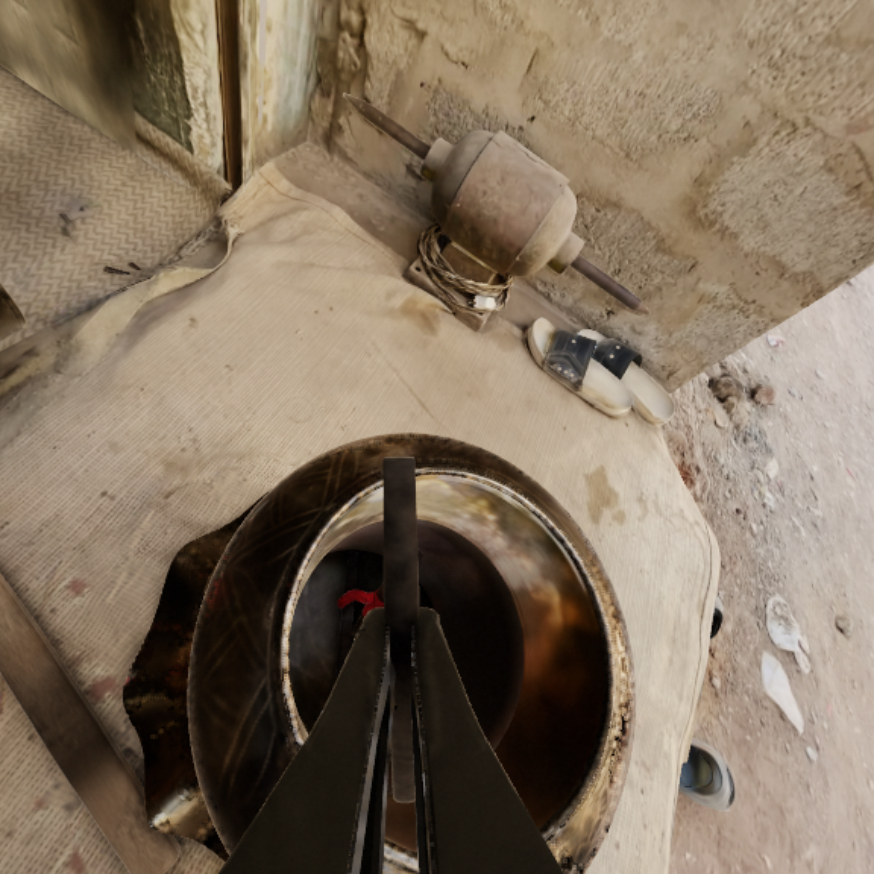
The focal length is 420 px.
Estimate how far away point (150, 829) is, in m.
0.336
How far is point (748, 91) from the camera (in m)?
0.529
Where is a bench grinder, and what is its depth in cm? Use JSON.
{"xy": [477, 196], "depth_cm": 59.9}
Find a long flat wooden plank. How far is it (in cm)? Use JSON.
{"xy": [93, 757], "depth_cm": 34.4}
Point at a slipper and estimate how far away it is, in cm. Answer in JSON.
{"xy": [616, 357], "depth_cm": 78.6}
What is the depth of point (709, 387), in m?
1.411
